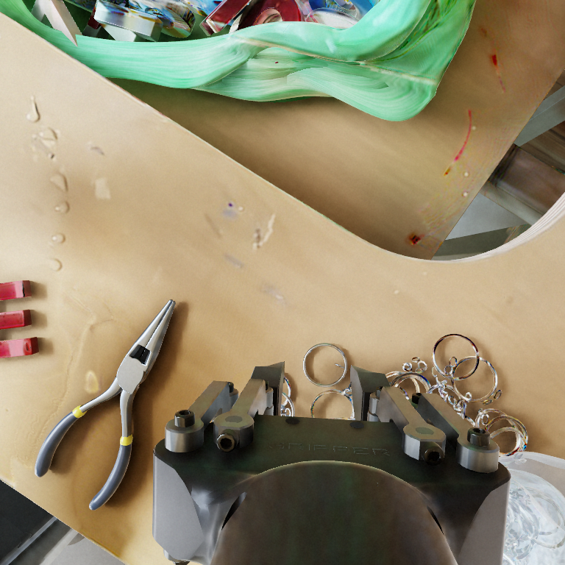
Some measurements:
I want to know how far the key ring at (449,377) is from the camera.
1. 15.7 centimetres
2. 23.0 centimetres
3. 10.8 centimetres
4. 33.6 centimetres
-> 2
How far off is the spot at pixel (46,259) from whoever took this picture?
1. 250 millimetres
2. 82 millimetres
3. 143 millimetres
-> 1
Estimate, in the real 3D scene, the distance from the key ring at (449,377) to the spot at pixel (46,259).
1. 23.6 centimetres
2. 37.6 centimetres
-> 1
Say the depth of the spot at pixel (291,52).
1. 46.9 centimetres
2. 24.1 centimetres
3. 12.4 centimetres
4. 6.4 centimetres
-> 2
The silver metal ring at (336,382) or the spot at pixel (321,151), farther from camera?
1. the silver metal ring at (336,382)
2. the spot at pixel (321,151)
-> 2
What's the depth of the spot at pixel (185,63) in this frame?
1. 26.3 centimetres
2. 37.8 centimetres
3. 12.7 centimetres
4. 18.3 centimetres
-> 1
